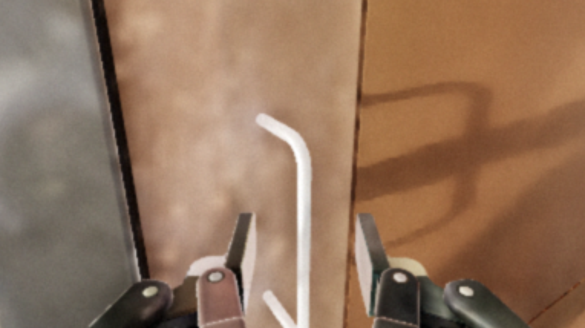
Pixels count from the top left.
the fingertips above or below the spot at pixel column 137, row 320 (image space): Above
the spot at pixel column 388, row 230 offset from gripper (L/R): 2 inches right
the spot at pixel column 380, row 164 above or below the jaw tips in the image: Above
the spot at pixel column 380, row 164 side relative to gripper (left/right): Right
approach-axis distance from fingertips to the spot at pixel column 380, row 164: 2 inches
